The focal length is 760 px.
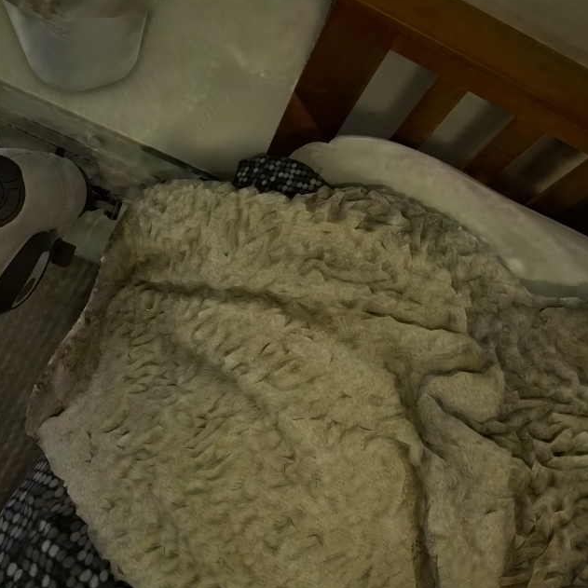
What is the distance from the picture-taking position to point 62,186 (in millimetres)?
810

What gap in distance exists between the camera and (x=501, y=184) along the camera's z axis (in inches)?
47.89

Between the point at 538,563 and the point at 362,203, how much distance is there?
0.384 m

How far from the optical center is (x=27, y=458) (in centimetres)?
139.2

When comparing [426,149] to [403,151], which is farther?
[426,149]

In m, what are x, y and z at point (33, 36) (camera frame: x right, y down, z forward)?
(-0.265, -0.261, 0.774)

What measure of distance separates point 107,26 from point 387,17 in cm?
27.9

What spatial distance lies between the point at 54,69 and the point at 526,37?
50.0 cm

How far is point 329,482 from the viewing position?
2.351 feet

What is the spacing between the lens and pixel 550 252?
0.887 meters

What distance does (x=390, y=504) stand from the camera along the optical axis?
2.376 feet

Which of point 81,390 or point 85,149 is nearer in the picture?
point 81,390

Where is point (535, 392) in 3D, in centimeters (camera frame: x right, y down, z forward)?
(24.8, 10.2, 78.5)

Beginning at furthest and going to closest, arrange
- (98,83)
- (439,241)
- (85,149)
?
(85,149) > (98,83) > (439,241)

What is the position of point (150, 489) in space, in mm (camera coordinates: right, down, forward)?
(-141, 193, 752)

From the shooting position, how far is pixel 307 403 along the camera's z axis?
736 mm

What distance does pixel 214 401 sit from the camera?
772 millimetres

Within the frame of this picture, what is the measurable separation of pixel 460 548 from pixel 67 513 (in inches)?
16.20

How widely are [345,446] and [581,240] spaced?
0.404 m

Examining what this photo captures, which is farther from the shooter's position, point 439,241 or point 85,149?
point 85,149

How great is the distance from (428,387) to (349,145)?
288mm

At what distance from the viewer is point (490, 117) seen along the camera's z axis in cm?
108.5

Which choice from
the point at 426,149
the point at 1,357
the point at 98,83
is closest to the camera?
the point at 98,83
